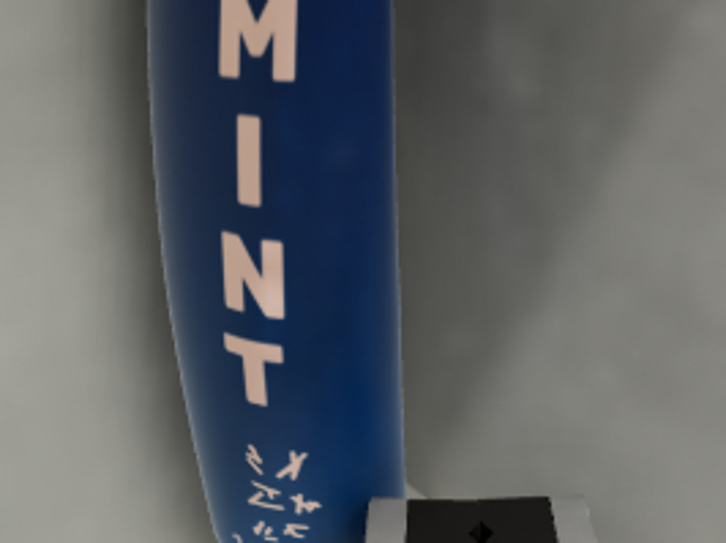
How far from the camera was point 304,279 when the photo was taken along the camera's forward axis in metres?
0.067

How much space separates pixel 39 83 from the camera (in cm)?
7.5

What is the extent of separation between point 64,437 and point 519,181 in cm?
7.9

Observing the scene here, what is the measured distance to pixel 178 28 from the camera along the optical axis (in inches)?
2.50

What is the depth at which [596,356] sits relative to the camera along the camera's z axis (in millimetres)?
94

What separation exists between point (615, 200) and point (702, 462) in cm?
4.0

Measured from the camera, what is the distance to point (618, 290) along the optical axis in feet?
0.285

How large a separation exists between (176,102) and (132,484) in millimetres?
69

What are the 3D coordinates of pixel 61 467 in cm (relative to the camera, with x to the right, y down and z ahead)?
(-4.8, 3.2, 9.5)

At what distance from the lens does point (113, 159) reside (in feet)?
0.281

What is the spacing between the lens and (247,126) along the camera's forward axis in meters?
0.061

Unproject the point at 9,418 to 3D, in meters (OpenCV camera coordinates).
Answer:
(-0.052, 0.022, 0.087)

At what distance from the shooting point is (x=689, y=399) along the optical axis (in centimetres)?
8.3

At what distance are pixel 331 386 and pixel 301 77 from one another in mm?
35

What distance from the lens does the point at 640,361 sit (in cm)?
8.8

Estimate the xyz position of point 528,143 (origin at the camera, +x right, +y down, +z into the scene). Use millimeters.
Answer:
(23, -18, 91)
